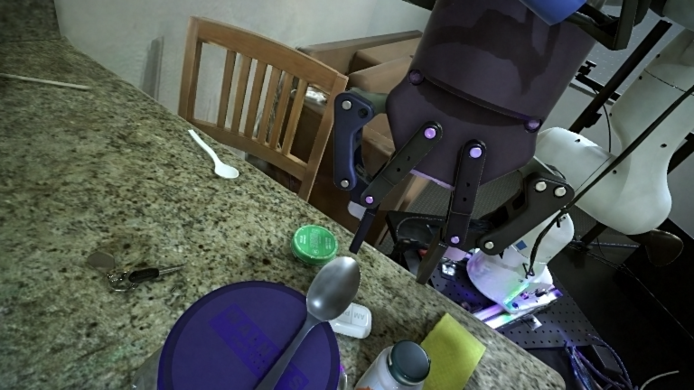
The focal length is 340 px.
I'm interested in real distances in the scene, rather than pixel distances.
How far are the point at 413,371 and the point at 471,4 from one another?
0.990ft

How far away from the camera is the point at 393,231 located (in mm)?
985

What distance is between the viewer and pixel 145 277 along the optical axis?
0.41 meters

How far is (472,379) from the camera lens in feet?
1.48

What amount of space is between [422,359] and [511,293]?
541 mm

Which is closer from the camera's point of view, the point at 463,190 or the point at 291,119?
the point at 463,190

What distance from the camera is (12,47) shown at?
69.0 centimetres

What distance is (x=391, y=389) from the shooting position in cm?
32.4

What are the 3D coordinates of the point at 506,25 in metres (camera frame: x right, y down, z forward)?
(0.063, -0.067, 0.135)

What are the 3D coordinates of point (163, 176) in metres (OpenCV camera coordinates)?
(-0.297, -0.030, 0.552)

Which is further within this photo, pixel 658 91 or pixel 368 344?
pixel 658 91

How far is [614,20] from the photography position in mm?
101

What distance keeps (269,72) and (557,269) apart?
133.8cm

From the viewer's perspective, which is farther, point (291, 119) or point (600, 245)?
point (600, 245)

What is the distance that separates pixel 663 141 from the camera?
1.754 feet

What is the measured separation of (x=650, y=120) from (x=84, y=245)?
82.1cm

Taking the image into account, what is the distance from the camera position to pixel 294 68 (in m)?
0.98
